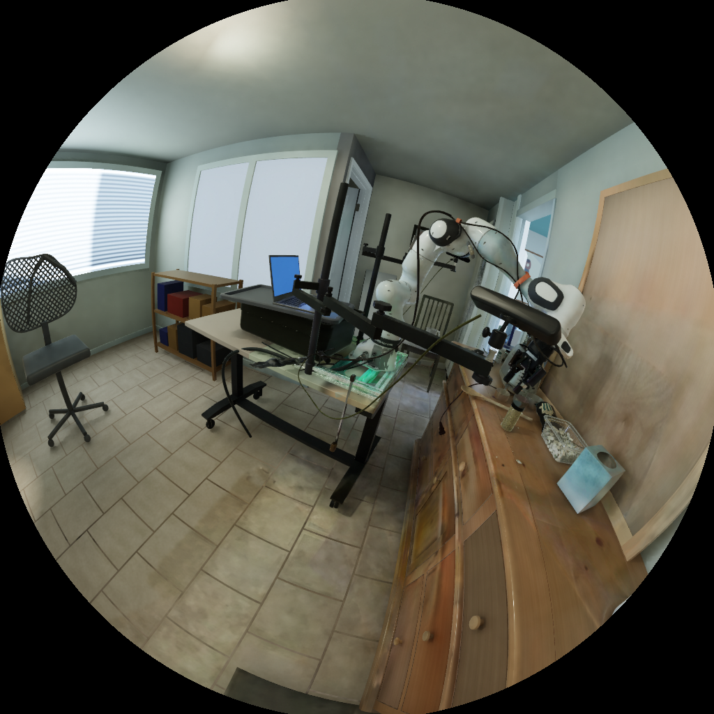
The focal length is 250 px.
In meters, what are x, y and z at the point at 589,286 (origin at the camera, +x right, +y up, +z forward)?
(0.985, 0.297, 0.706)

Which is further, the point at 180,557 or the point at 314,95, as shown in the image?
the point at 314,95

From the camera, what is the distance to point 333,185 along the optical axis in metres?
1.620

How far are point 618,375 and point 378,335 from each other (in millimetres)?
781

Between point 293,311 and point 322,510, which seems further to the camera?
point 322,510

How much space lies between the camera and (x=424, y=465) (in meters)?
1.349

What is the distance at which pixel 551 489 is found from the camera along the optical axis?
0.428 meters

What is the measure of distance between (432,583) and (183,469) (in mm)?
1403

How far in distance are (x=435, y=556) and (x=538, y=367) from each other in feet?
2.336

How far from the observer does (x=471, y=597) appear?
349 millimetres

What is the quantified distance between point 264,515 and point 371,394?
2.856ft

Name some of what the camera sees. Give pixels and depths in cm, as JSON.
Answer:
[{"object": "blue tissue box", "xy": [590, 462], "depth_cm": 36.5}, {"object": "cabinet drawer", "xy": [474, 475], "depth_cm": 67.9}]

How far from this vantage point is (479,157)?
1.319 metres

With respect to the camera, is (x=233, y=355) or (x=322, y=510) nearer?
(x=322, y=510)

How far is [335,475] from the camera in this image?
1429mm

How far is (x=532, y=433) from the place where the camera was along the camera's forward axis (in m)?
0.658

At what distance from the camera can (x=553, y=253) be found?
1.114 meters

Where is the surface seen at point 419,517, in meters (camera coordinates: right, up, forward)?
(0.312, -0.799, 1.049)
